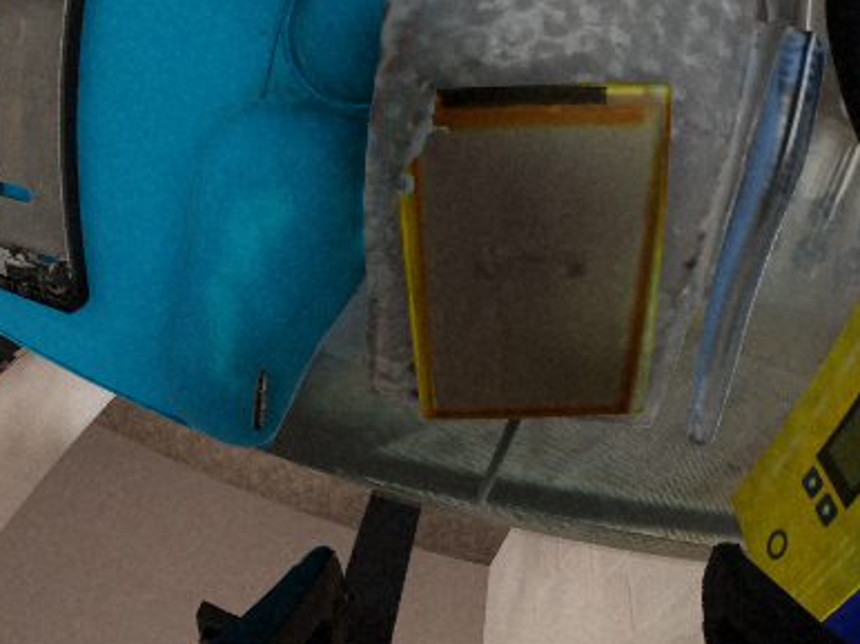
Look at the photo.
How wide do my fingers need to spread to hold the grey battery?
A) 15.4 centimeters
B) 6.4 centimeters
C) 23.8 centimeters
D) 9.9 centimeters
B

Find the distance between the grey battery and the camera.
A) 11.5 centimeters
B) 6.9 centimeters
C) 4.1 centimeters
A

